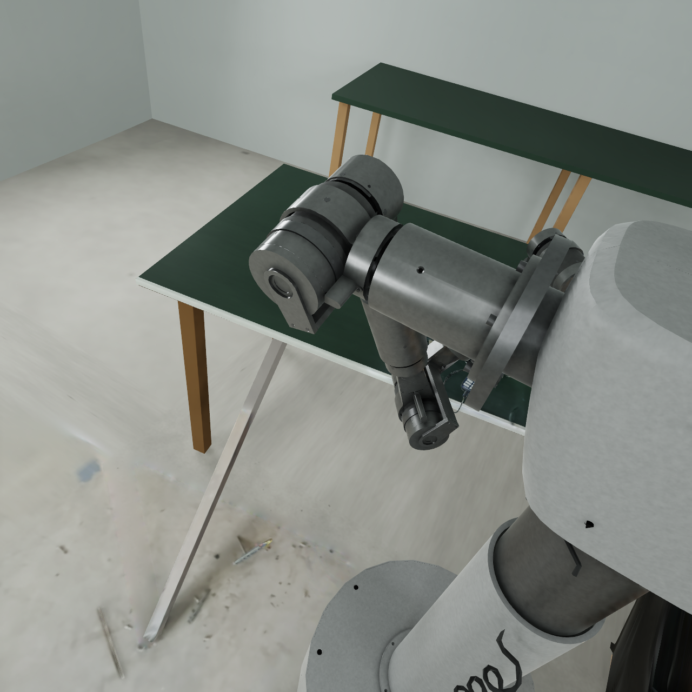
checking depth order, point 415,578 or point 452,669 nearer the camera? Tell me briefly. Going with point 452,669.
Which object lies further away from the lens, the long grey bar at pixel 279,348 or point 657,440? Answer in a sentence. The long grey bar at pixel 279,348 is further away.
What distance is point 405,601 from the camera at? Tell me briefly. Approximately 1150 millimeters.
Does the camera see point 498,276 from a shorter distance than point 570,397? No.
